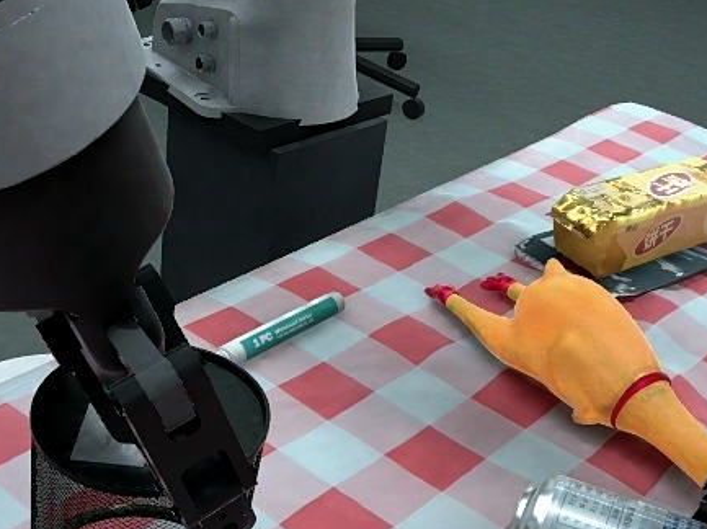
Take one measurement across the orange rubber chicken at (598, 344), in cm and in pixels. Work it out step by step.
True size ≈ 6.7 cm
Opposite edges: (556, 396), (626, 310)
Apparent size = √((626 - 556)² + (396 - 310)²) = 111 px
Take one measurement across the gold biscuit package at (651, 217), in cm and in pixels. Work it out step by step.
True size ≈ 6.8 cm
Opposite edges: (638, 171), (663, 256)
Apparent size = √((663 - 638)² + (256 - 171)²) = 89 px
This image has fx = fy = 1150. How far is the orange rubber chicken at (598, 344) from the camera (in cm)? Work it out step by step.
Distance = focal length × true size / apparent size = 1150 × 6.7 / 111 = 69.4 cm
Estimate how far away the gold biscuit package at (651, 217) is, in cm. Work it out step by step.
Distance = focal length × true size / apparent size = 1150 × 6.8 / 89 = 87.9 cm
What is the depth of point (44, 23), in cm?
27.2
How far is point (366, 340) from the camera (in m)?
0.726
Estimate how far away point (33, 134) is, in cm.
28.2
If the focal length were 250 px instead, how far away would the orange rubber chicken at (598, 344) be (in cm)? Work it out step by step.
Distance = focal length × true size / apparent size = 250 × 6.7 / 111 = 15.1 cm
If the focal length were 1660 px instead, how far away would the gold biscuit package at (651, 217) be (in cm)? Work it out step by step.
Distance = focal length × true size / apparent size = 1660 × 6.8 / 89 = 126.8 cm
